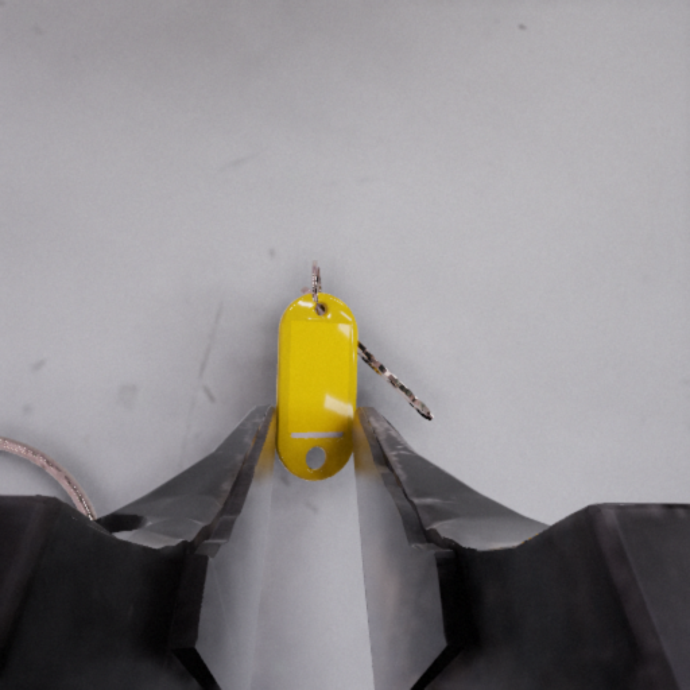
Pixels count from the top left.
How far is the metal keyring at pixel (73, 491) to point (84, 107)? Reply in plain English.
The distance of the metal keyring at pixel (73, 491) from point (84, 107) is about 11.8 cm.
I want to know how far point (617, 449) is from the camera. Reply in plain English.
Point (617, 449) has a depth from the camera of 17.9 cm.
Tell me: point (368, 441) or the metal keyring at pixel (73, 491), which is nearer the camera? Reply in plain English.
When point (368, 441) and the metal keyring at pixel (73, 491) are compared by distance to the camera, the closer is point (368, 441).
If I'm looking through this camera, how far away is point (123, 364)? Reply in plain English.
Point (123, 364) lies at roughly 16.9 cm from the camera.
